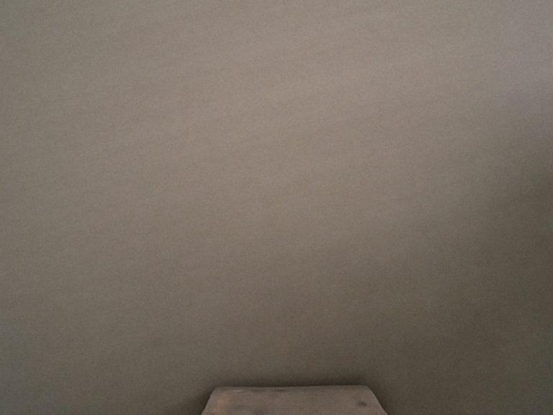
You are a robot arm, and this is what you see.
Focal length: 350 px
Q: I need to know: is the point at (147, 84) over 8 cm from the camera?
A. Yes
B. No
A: A
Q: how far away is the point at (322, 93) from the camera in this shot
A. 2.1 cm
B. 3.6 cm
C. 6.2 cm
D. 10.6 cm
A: D
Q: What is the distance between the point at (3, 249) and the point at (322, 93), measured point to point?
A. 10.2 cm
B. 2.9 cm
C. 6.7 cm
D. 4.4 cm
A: A
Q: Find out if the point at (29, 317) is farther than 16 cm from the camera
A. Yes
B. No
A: B
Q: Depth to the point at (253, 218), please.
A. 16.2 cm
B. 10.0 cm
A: B
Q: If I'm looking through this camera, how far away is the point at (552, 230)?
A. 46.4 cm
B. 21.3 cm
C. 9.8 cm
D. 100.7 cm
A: C
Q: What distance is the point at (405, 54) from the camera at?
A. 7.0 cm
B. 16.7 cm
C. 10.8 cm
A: C
